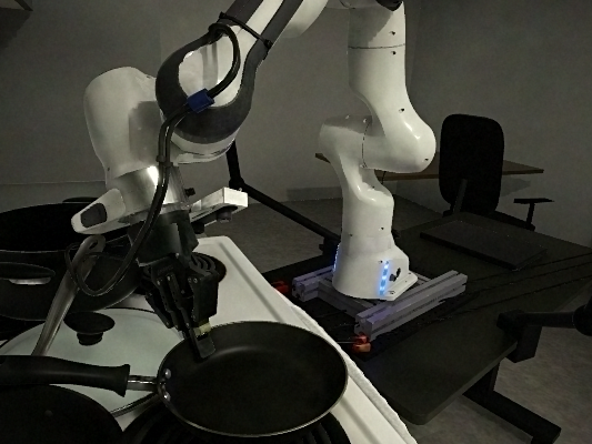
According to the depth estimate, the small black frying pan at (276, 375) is 53.4 cm from the camera.
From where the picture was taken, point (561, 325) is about 73.5 cm away.
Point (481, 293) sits 117.3 cm from the camera.
